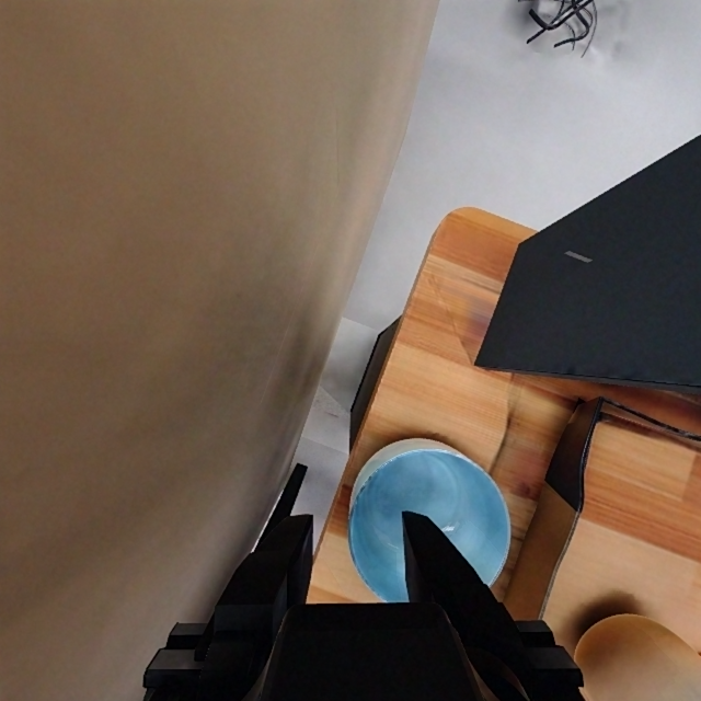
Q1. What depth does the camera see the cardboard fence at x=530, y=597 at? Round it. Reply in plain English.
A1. Measured from the camera, the cardboard fence at x=530, y=597 is 11 centimetres away.

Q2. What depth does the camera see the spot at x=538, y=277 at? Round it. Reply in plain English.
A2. Measured from the camera, the spot at x=538, y=277 is 11 centimetres away.

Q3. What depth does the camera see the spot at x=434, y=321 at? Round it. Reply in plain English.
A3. Measured from the camera, the spot at x=434, y=321 is 13 centimetres away.

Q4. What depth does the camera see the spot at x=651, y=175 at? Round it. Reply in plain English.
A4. Measured from the camera, the spot at x=651, y=175 is 8 centimetres away.

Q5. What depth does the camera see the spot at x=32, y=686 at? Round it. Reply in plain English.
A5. Measured from the camera, the spot at x=32, y=686 is 7 centimetres away.

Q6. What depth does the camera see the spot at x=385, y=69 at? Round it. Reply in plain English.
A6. Measured from the camera, the spot at x=385, y=69 is 21 centimetres away.

